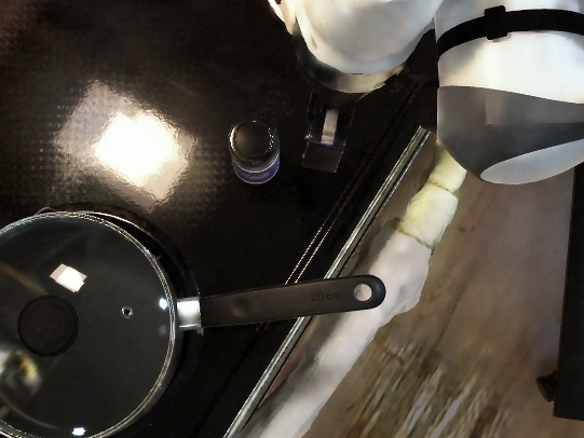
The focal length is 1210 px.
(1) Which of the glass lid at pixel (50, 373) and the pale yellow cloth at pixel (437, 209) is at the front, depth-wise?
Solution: That would be the glass lid.
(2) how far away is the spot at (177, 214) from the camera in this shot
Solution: 117.4cm.
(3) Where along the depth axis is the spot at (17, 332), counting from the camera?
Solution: Roughly 100.4cm from the viewpoint.
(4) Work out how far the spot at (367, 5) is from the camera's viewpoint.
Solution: The spot at (367, 5) sits about 69.0cm away.
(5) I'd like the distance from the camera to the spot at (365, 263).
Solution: I'd say 125.5cm.
